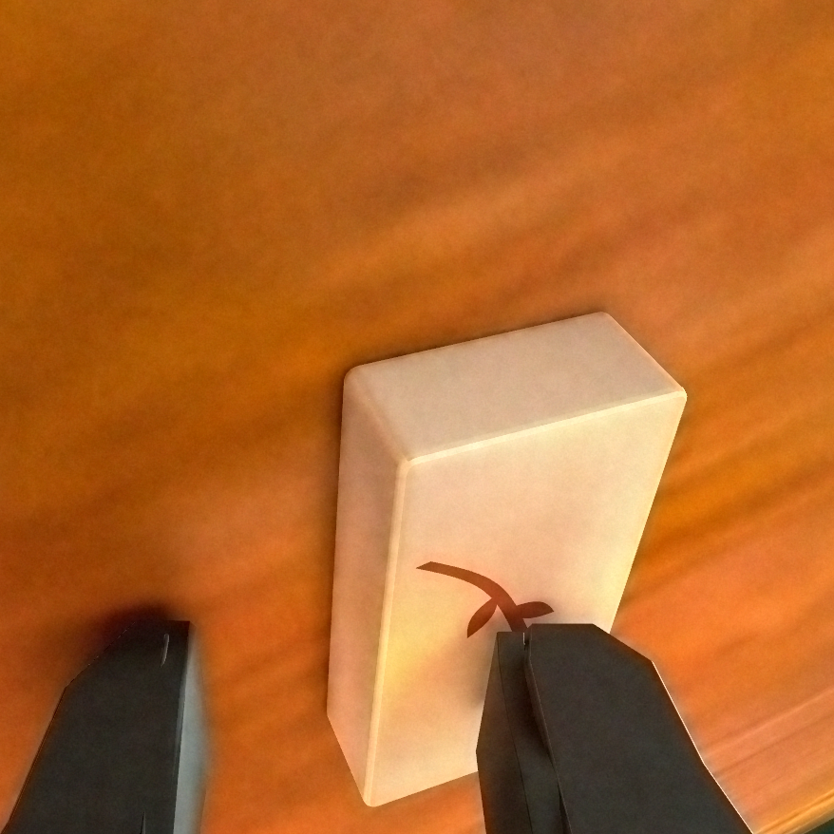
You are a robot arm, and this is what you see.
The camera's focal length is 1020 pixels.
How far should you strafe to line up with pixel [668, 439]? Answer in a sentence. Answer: Compared with the fingertips, pixel [668, 439] sits off to the side by 31 mm to the right.
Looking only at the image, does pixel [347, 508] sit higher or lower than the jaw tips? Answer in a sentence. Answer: Pixel [347, 508] is higher in the image.
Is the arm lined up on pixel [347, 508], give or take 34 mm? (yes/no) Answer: yes
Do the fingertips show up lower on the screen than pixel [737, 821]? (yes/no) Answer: No.
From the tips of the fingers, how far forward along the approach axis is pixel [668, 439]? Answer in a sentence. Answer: In the pointing direction, the distance still to close between the jaws and pixel [668, 439] is 7 mm.
